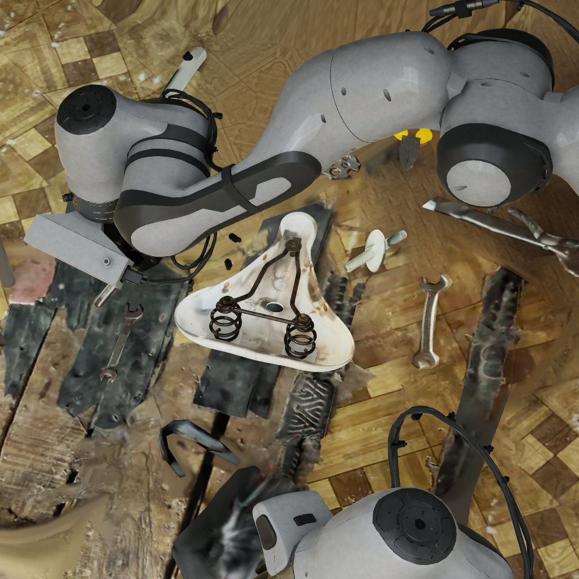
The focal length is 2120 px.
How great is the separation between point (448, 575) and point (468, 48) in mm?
718

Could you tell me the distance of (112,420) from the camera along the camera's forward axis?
8.594ft

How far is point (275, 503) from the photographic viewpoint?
1846mm

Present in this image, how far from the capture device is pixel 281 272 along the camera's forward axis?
9.102ft

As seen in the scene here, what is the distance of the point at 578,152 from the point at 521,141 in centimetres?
6.8

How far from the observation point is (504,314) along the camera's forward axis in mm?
2760

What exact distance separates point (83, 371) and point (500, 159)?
0.73 meters

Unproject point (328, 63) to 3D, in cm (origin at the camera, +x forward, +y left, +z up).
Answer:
(225.0, -4.2, 24.0)

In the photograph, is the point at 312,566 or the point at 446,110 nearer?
the point at 312,566

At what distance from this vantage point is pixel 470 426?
8.673ft

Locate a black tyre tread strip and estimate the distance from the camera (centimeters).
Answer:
(302, 428), 262.6 centimeters

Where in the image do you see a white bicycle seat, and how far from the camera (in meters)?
(310,336), 2.711 meters

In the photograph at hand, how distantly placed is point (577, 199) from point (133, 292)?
0.62 metres

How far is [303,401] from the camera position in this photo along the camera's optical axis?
2.65 meters

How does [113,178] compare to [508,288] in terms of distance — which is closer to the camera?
[113,178]

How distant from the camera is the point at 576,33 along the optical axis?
2298 millimetres

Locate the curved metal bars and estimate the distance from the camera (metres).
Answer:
(564, 256), 2.817 metres

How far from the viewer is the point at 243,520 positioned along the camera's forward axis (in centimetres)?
253.2

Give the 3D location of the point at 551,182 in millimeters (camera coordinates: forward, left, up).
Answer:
(2905, -360, 146)
